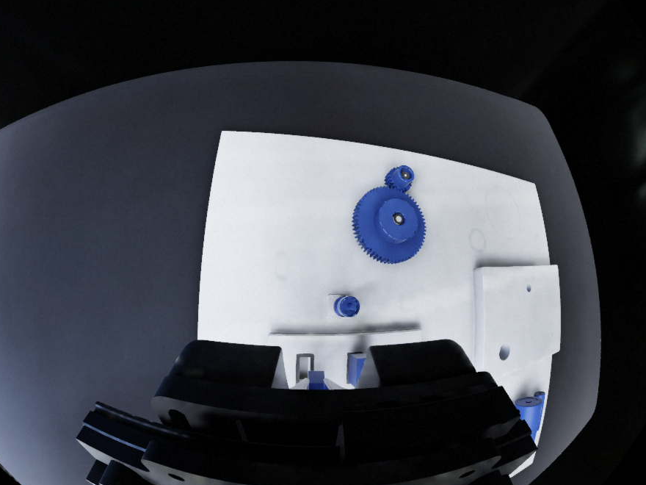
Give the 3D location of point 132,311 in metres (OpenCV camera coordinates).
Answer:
(-0.144, 0.055, 0.164)

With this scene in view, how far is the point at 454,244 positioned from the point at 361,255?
9.4 centimetres

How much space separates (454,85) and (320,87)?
0.663 feet

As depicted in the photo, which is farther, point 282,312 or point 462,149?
point 462,149

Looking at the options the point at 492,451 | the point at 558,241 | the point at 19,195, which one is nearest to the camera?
the point at 492,451

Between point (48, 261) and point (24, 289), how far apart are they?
0.156 feet

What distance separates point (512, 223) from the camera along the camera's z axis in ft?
0.821

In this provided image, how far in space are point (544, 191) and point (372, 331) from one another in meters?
0.332

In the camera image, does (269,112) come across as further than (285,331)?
Yes

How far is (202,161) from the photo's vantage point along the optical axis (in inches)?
7.94

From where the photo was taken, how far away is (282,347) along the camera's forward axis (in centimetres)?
16.9

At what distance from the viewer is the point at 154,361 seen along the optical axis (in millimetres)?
160

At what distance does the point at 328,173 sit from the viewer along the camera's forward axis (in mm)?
214

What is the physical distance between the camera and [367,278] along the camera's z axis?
201 mm

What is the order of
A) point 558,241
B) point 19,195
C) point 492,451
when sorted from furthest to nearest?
1. point 558,241
2. point 19,195
3. point 492,451

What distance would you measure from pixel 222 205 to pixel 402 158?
0.538 ft

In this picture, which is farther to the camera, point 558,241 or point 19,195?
point 558,241

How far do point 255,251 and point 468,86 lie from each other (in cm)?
37.0

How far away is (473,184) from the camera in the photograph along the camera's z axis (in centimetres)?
24.8

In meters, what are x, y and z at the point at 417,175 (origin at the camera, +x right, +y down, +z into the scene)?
(0.088, -0.061, 0.233)

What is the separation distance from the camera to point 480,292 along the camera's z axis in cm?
21.0

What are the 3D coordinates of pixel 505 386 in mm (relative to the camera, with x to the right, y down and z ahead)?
(191, 151, 206)

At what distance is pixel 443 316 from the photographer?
208 millimetres
